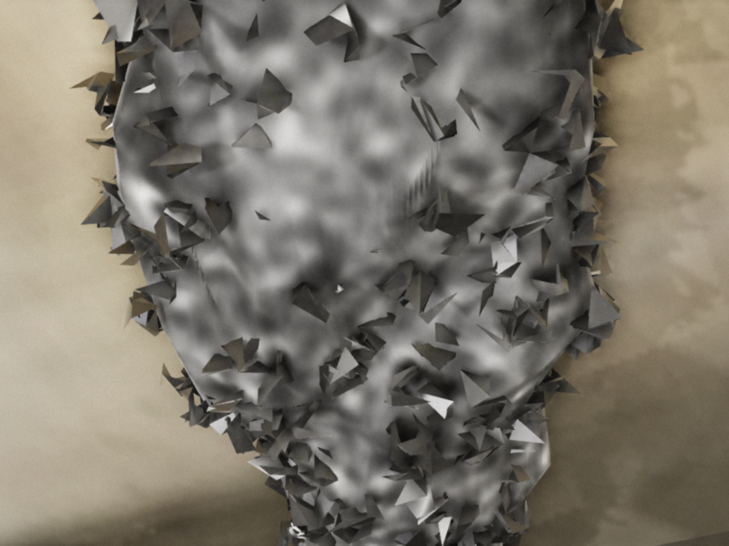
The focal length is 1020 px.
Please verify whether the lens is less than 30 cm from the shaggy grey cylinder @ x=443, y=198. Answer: Yes.
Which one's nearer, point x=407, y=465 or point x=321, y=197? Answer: point x=321, y=197
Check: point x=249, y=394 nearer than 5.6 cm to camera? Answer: No.
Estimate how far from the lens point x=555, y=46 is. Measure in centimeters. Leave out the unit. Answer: 9.7
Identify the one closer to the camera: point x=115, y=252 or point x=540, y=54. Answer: point x=540, y=54
